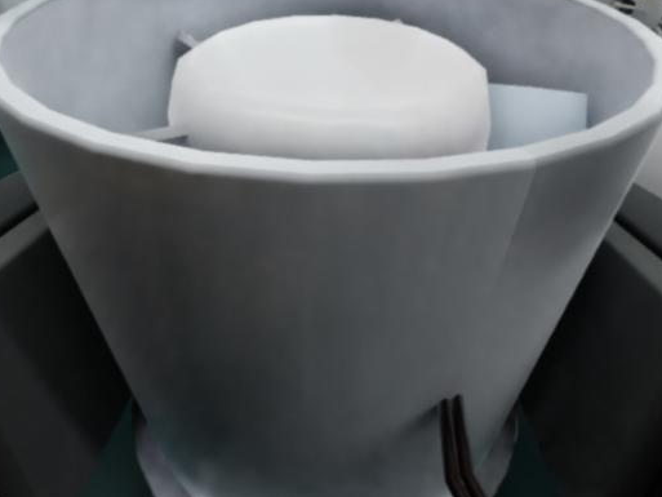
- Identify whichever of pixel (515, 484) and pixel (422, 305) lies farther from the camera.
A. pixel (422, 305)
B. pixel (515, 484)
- B. pixel (515, 484)
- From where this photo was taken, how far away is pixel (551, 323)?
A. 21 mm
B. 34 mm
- B. 34 mm
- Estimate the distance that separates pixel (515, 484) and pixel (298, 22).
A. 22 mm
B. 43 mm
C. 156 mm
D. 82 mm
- D. 82 mm
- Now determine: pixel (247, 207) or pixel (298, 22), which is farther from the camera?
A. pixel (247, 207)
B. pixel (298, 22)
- B. pixel (298, 22)
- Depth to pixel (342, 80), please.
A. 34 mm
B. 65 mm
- A. 34 mm
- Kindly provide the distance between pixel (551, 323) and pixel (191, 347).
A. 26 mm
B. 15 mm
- A. 26 mm
